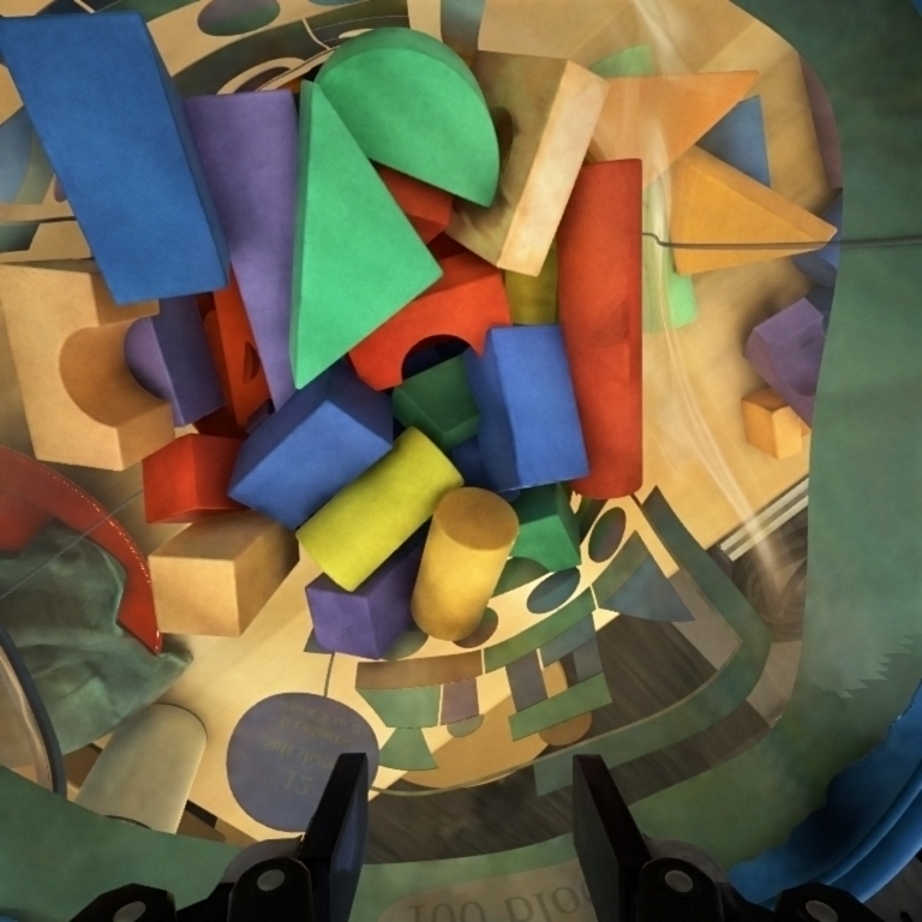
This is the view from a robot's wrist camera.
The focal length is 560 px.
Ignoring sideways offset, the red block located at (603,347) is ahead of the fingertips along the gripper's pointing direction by 11.6 centimetres.
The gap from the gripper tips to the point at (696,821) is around 7.9 centimetres.
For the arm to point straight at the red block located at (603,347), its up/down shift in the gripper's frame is 12.7 centimetres up.
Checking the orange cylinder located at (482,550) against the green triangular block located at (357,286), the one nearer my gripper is the orange cylinder.
